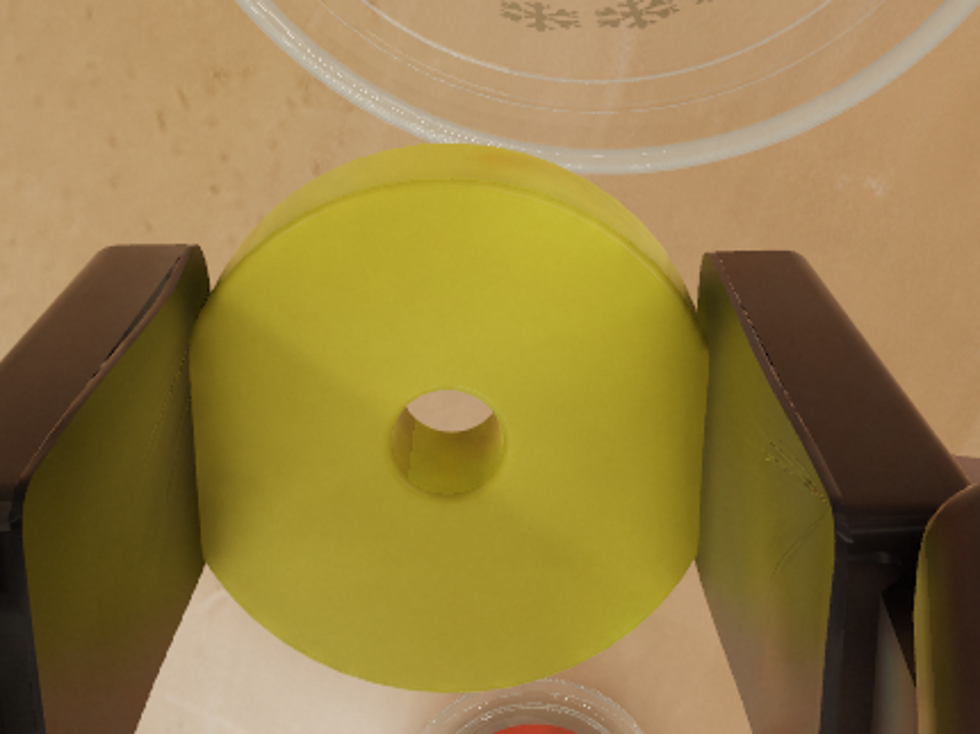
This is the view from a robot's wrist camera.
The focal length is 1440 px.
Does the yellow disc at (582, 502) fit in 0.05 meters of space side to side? Yes.
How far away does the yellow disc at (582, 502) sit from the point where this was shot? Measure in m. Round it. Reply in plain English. The yellow disc at (582, 502) lies at roughly 0.09 meters from the camera.
